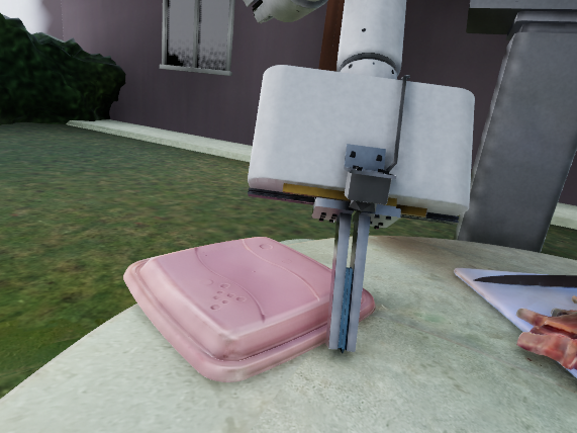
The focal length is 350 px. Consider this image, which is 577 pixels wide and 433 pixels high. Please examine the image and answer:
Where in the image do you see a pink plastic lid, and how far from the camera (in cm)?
[267, 283], 28.0 cm

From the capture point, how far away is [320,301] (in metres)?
0.264

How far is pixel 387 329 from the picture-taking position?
269mm

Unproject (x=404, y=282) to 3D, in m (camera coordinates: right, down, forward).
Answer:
(0.118, 0.067, 0.351)

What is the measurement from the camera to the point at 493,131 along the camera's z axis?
2.041 feet

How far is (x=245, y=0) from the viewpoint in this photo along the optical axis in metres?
0.520

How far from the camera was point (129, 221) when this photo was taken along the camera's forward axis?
1.926 m

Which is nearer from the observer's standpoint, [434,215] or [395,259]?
[434,215]

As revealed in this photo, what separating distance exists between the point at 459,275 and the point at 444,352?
0.150 meters

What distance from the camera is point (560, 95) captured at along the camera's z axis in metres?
0.570

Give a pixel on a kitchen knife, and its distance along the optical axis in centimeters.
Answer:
(556, 279), 38.3 centimeters

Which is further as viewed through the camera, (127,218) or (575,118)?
(127,218)

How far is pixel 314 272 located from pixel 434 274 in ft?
0.503

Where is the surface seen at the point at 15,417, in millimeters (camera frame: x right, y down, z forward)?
(-128, 94, 165)

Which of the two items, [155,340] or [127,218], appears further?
[127,218]

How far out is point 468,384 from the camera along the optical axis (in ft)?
0.726

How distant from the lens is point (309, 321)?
24.9 cm

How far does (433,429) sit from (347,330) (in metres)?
0.071
